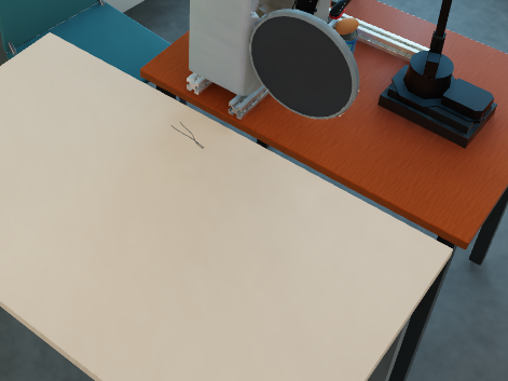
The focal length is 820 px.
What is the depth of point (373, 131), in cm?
198.4
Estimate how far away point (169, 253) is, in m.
1.738
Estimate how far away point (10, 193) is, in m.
1.862
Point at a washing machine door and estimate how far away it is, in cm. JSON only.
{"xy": [283, 43], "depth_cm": 182.1}
